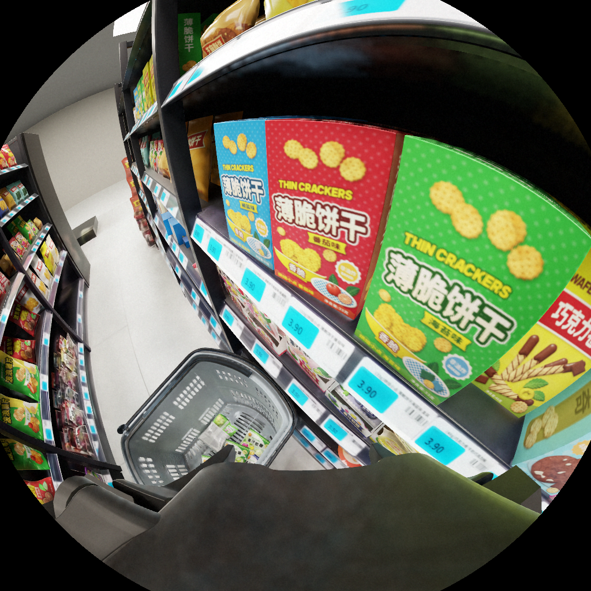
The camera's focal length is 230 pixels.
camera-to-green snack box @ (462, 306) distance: 0.092 metres
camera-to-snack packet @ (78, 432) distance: 0.503 metres
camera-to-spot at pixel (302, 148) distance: 0.126 metres
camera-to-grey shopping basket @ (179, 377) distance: 0.572 metres
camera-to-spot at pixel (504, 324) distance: 0.074 metres
